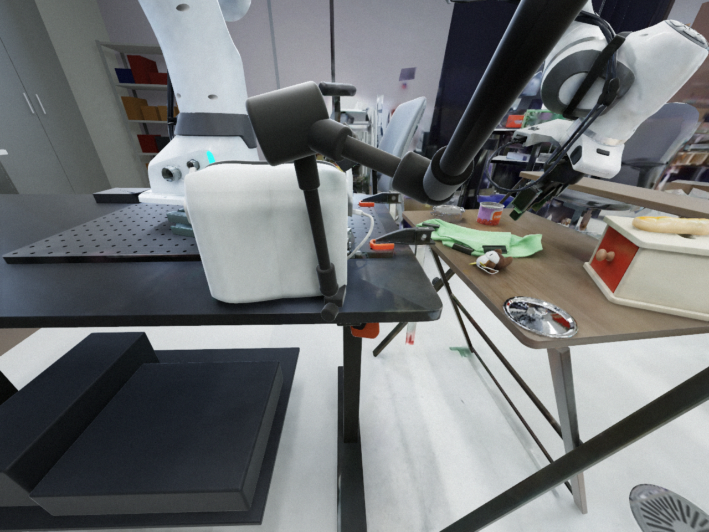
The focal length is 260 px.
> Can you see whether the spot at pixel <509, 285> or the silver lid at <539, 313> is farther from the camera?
the spot at pixel <509, 285>
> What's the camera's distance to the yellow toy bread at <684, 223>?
roughly 40 cm
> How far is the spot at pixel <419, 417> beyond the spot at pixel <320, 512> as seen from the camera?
roughly 24 cm
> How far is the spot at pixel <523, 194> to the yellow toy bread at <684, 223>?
roughly 23 cm
